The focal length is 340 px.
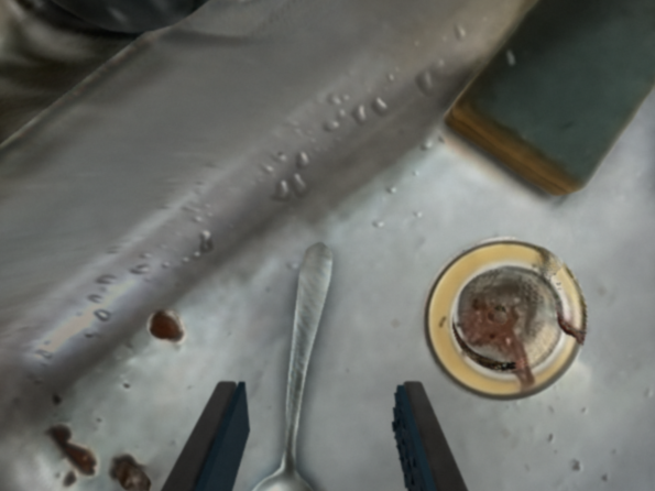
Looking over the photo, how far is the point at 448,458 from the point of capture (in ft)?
0.26

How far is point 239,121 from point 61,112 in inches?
2.63

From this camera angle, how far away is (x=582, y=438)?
18.6 centimetres

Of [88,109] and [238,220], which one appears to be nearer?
[88,109]

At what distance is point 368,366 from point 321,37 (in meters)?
0.16

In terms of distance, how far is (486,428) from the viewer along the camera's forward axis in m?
0.19

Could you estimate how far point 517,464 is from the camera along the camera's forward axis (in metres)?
0.19

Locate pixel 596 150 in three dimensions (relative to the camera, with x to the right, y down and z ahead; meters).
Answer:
(0.136, -0.047, 0.173)

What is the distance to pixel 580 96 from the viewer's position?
174mm

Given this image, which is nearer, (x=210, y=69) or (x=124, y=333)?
(x=210, y=69)

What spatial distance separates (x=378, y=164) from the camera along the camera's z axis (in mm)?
193

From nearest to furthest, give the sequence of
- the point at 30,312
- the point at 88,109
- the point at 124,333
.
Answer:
the point at 88,109
the point at 30,312
the point at 124,333

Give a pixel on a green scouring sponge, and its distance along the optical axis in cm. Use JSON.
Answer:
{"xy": [577, 40], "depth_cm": 17.2}

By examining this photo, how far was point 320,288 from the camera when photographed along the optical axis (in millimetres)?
186

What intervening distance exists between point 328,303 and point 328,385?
48 mm

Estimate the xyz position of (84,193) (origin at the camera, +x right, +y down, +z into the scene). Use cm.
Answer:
(-8.2, -1.7, 11.6)

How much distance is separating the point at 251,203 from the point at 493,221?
13.8 cm

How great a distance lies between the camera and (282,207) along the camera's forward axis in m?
0.19

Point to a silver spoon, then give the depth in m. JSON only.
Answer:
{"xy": [272, 490], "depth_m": 0.180}
